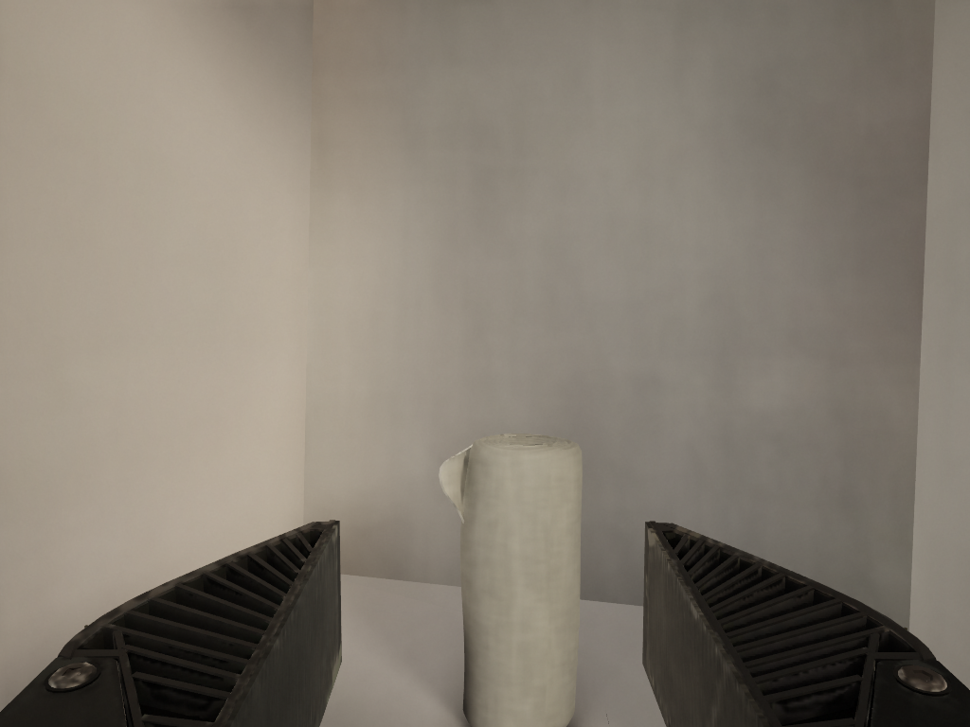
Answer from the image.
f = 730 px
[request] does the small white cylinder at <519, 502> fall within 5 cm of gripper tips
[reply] no
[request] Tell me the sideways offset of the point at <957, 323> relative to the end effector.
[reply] 16.8 cm right
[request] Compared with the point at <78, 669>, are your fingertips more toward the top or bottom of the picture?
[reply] top
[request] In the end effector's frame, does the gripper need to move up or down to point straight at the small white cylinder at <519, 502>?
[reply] down
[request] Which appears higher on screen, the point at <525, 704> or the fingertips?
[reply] the fingertips
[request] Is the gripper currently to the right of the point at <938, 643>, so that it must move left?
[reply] no
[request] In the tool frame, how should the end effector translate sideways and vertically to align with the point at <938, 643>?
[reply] 16.6 cm right, 8.7 cm down
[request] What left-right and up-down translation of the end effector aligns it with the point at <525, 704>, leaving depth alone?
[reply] 1.0 cm right, 7.2 cm down
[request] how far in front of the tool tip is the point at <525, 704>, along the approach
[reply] 6.9 cm
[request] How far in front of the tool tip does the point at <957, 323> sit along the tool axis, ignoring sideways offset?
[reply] 13.9 cm
